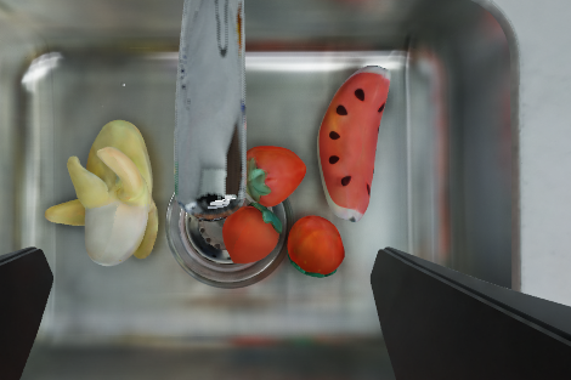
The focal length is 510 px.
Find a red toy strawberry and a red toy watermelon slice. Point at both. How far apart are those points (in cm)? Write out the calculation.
Red toy strawberry: pixel (249, 239), depth: about 43.7 cm
Red toy watermelon slice: pixel (351, 170), depth: about 42.3 cm
Difference in the image plane: about 10.3 cm
Depth difference = 43.7 - 42.3 = 1.4 cm
Total distance = sqrt(difference in the image plane^2 + depth difference^2) = sqrt(10.3^2 + 1.4^2) = 10.4 cm
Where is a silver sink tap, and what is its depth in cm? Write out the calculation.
Pixel: (202, 81)
Edges: (176, 81), (245, 81)
Size in the image = 245 - 176 = 69 px
Physical size: about 2.5 cm
Distance from the camera = focal length * physical size / size in the image = 510 * 2.5 / 69 = 18.5 cm
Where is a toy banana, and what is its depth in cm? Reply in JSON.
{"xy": [113, 158], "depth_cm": 39.1}
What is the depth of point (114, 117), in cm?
47.2
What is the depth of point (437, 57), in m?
0.45
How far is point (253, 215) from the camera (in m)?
0.44
